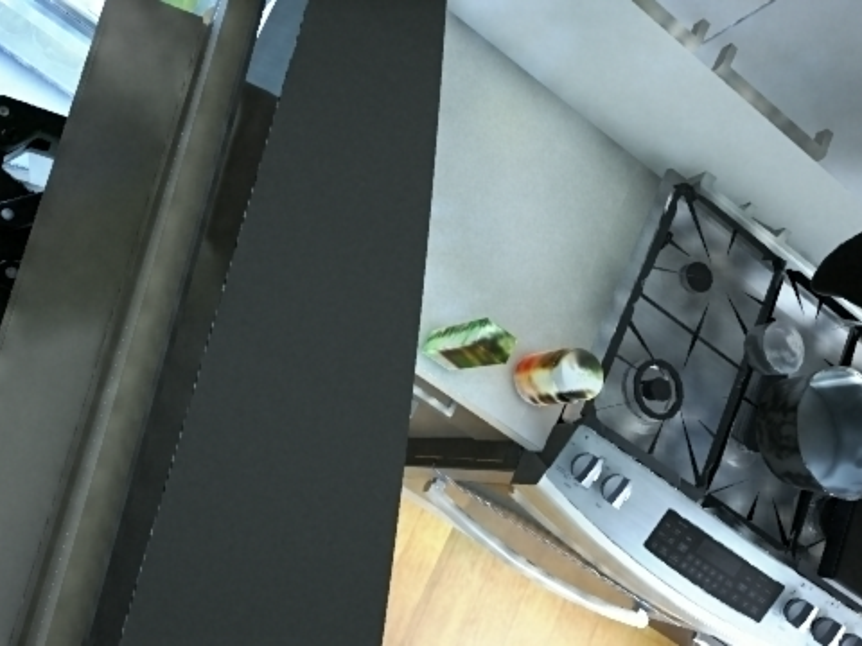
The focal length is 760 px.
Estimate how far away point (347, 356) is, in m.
0.265
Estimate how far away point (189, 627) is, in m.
0.234
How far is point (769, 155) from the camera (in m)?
1.319
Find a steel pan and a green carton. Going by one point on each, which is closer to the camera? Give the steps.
Steel pan: at (818, 431), depth ≈ 142.3 cm
Green carton: at (482, 334), depth ≈ 110.8 cm
Depths: 110.8 < 142.3
Closer: green carton
